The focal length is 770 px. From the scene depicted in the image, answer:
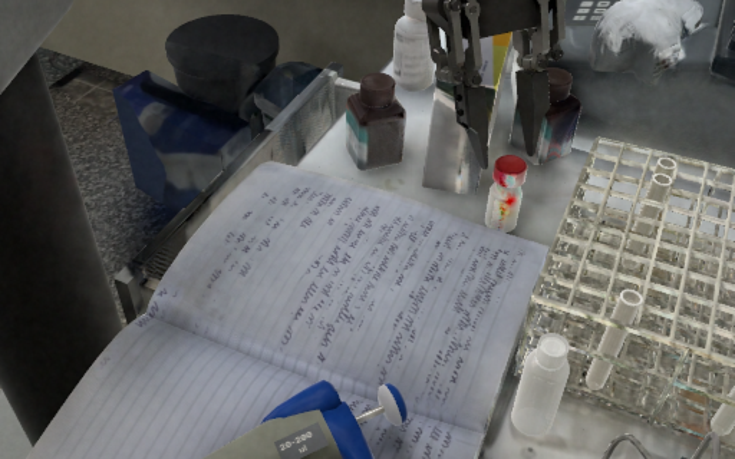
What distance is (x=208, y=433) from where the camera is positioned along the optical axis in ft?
1.381

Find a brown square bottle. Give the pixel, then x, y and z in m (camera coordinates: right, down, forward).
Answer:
(385,142), at (0.014, -0.068, 0.606)

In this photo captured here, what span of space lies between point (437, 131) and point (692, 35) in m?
0.223

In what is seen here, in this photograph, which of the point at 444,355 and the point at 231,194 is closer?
the point at 444,355

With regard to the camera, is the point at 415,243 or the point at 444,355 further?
the point at 415,243

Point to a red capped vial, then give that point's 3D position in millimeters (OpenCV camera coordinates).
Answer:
[500,198], at (94, -22, 547)

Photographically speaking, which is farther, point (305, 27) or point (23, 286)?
point (305, 27)

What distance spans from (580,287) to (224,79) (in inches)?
54.90

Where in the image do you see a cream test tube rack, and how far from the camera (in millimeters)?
(676,369), 417 millimeters

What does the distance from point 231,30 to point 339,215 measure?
4.522 ft

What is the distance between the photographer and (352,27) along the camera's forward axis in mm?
1883

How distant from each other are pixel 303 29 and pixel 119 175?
61.1cm

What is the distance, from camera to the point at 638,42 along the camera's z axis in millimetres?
572

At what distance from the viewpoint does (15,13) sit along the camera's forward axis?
0.510m

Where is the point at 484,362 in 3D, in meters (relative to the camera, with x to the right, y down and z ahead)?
(0.068, 0.078, 0.450)

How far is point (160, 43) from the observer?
2.217 meters

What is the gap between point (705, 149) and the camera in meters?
0.596

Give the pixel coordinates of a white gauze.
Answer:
(635, 30)

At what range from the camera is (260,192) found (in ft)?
1.839

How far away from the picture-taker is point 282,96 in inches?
67.46

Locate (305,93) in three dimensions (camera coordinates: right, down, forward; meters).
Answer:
(-0.083, -0.179, 1.018)
